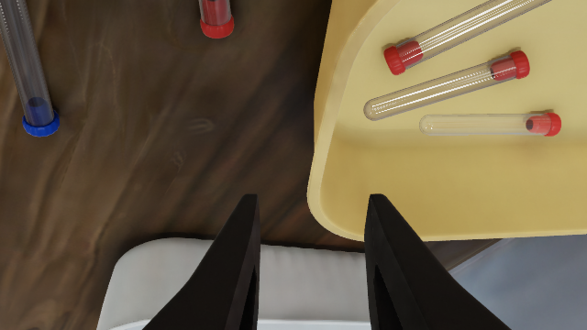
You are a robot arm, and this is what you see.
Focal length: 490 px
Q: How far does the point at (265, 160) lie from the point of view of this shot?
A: approx. 28.9 centimetres
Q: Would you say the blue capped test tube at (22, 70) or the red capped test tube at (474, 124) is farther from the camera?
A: the red capped test tube
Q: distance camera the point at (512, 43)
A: approx. 23.7 centimetres
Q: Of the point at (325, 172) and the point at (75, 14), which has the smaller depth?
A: the point at (75, 14)
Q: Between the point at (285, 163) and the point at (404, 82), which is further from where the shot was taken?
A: the point at (285, 163)
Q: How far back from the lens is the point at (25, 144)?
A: approx. 25.4 centimetres
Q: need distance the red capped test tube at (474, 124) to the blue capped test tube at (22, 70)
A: approx. 22.0 centimetres
